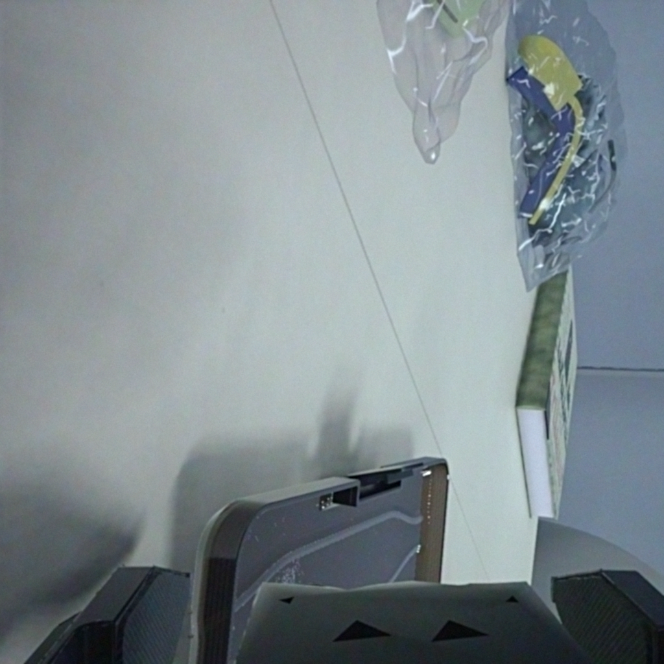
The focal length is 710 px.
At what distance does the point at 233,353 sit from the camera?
8.27 inches

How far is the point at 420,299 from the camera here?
38.1 cm

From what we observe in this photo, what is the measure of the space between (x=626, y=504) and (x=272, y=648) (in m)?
1.180

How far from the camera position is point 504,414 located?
61.1 centimetres

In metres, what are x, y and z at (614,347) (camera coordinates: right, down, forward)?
(0.419, 0.024, 1.052)

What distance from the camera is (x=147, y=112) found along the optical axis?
0.172 metres

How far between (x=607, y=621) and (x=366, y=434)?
0.185 m

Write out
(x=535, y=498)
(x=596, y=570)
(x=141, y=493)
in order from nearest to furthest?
(x=596, y=570) → (x=141, y=493) → (x=535, y=498)

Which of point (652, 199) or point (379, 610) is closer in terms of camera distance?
point (379, 610)

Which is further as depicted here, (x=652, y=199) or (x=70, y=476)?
(x=652, y=199)

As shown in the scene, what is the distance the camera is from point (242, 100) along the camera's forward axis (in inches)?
8.36

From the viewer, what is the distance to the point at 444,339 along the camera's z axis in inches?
16.80

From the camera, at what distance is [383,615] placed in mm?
78

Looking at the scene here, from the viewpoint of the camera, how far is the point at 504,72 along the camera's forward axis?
0.585 m

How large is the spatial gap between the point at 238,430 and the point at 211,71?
0.339 ft

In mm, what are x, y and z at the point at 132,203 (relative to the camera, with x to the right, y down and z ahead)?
(-47, -31, 168)

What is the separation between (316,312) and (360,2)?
136 mm
